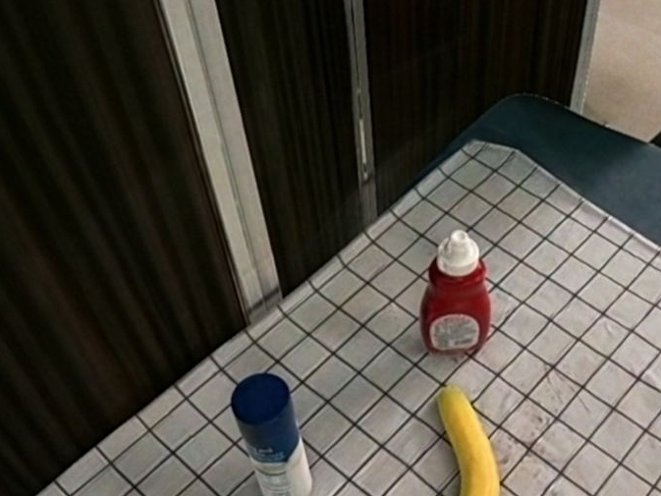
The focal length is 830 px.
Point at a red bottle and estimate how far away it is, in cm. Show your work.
Location: (457, 308)
Opposite edges: (420, 305), (490, 305)
Span in the image = 490 - 420 = 70 px
True span ≈ 7.2 cm
Distance = focal length · true span / span in the image = 830 · 7.2 / 70 = 85.4 cm
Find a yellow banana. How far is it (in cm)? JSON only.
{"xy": [473, 454], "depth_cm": 78.8}
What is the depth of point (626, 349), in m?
0.90
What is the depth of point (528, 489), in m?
0.80
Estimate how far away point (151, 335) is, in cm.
91.8
